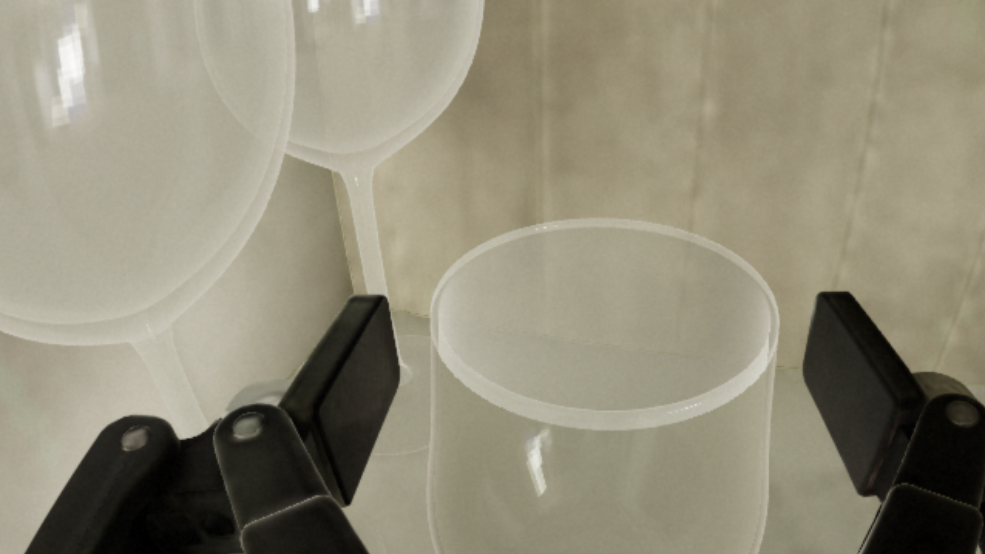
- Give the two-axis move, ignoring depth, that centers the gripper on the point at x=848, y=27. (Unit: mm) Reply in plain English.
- Needs 92 mm right and 59 mm up to point at the point at x=848, y=27.
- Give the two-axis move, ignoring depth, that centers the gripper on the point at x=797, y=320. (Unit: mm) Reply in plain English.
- Needs 91 mm right and 67 mm down to point at the point at x=797, y=320.
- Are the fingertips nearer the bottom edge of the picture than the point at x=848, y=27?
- Yes.
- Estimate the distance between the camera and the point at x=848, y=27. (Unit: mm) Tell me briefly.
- 186 mm.
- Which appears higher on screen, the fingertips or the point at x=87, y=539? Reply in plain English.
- The fingertips are higher in the photo.
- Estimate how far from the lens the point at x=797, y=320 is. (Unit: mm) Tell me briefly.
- Estimated at 244 mm.
